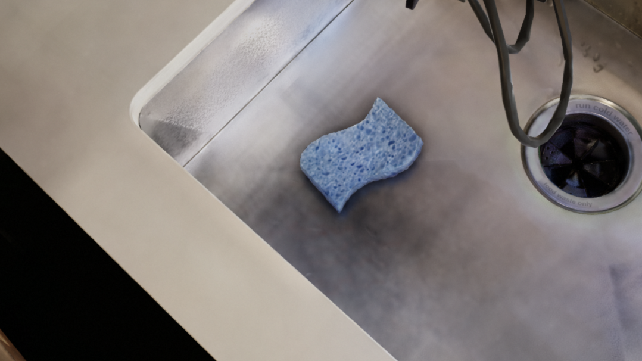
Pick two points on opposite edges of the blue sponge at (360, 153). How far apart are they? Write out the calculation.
True size ≈ 10.6 cm
Opposite edges: (315, 185), (406, 123)
Size in pixels = √((406 − 315)² + (185 − 123)²) = 110 px
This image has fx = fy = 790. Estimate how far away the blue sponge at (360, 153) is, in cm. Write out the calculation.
Depth = focal length × true size / size in pixels = 790 × 10.6 / 110 = 76.1 cm
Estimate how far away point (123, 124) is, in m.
0.61
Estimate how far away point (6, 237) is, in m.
1.35
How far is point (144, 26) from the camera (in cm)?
64.6
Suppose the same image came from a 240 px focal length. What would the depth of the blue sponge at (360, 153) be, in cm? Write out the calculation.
Depth = focal length × true size / size in pixels = 240 × 10.6 / 110 = 23.1 cm
